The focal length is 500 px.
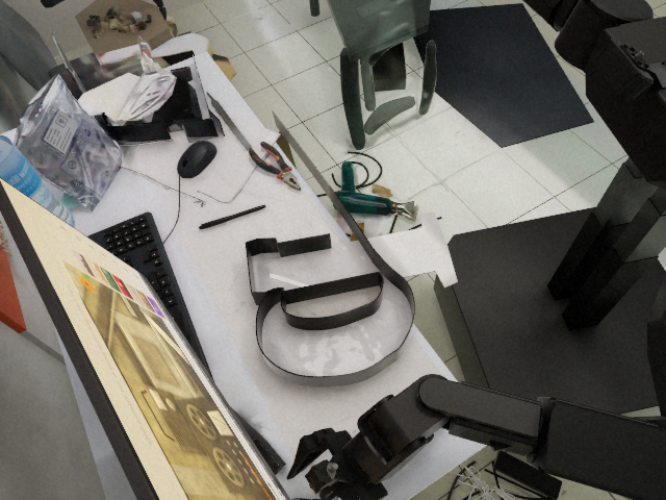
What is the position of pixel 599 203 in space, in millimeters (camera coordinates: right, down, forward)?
(592, -103, 1112)

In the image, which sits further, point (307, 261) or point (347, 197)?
point (347, 197)

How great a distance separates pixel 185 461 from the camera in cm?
46.3

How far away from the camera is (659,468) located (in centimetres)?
55.2

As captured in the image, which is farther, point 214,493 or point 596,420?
point 596,420

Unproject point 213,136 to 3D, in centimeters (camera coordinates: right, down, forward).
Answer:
(-27.6, -26.2, 116.2)

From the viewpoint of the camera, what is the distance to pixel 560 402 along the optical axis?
588 millimetres

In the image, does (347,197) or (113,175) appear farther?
(347,197)

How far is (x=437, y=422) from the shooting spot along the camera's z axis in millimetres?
628

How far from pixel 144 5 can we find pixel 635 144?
6.040ft

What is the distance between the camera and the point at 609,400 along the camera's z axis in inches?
49.40

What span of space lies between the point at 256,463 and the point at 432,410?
0.759 ft

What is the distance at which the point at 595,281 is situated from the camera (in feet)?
3.89

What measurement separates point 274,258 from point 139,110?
0.50m

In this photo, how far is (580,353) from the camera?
1.32 metres

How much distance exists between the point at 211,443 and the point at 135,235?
0.57 m

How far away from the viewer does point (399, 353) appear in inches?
32.44
